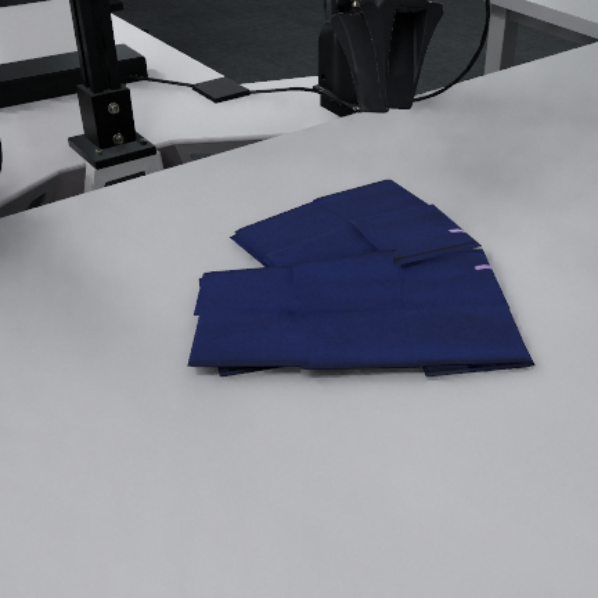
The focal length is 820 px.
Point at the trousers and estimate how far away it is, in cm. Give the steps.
Position in the image: (445, 316)
Edges: (202, 278), (495, 278)
Size in the image = 495 - 202 = 293 px
Physical size: about 23.9 cm
Depth = focal length * physical size / size in the image = 820 * 23.9 / 293 = 66.9 cm
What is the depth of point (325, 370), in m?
0.598
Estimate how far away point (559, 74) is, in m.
1.114
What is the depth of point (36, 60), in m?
1.048
